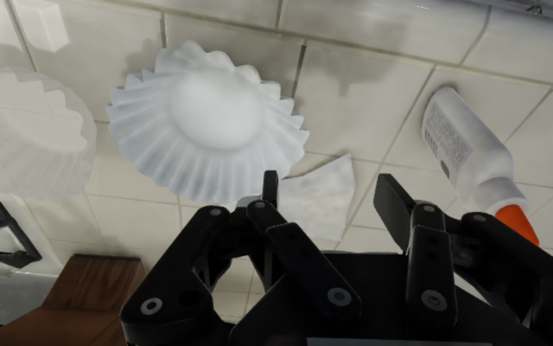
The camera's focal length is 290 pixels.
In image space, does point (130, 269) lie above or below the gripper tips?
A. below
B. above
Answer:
A.
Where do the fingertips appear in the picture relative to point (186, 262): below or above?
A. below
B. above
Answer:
B.
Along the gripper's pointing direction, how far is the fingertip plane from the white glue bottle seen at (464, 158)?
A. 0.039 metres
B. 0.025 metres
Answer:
A.
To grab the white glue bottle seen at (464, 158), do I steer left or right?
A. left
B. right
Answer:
B.
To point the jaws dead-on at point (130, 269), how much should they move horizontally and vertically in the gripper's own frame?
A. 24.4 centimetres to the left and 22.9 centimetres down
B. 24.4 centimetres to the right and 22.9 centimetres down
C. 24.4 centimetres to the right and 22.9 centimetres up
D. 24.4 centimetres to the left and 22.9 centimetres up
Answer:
A.
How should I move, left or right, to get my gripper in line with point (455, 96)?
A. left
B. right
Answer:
B.
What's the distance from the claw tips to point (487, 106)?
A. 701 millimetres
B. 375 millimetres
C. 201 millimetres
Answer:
C.
